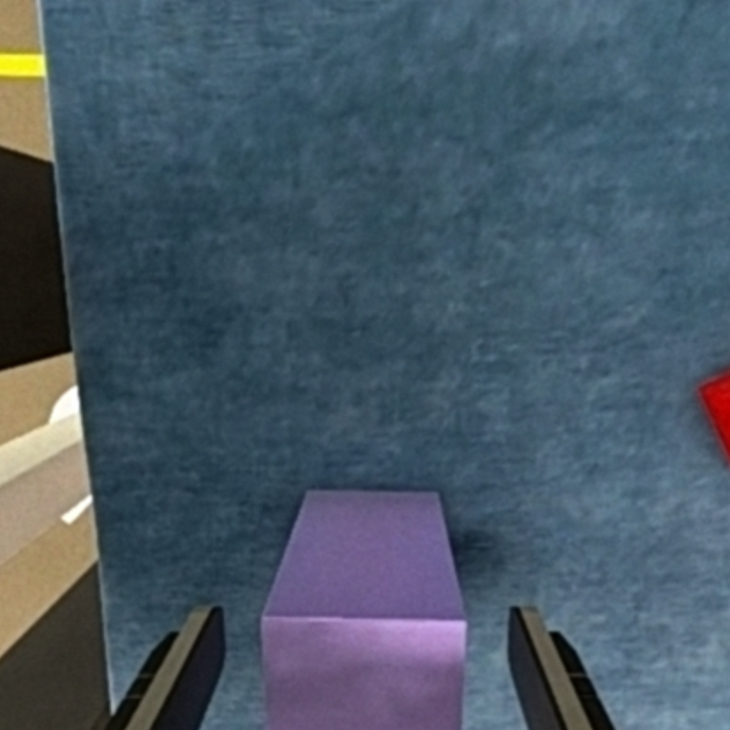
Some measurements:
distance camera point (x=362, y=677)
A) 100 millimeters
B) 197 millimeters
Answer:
A)
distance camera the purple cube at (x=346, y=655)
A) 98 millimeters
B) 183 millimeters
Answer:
A)
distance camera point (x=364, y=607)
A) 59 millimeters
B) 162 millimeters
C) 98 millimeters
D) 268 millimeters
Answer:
C)
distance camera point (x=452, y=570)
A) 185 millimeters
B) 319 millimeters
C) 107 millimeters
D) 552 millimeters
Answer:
C)
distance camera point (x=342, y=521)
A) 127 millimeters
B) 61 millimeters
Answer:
A)
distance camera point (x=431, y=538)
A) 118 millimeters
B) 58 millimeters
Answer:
A)
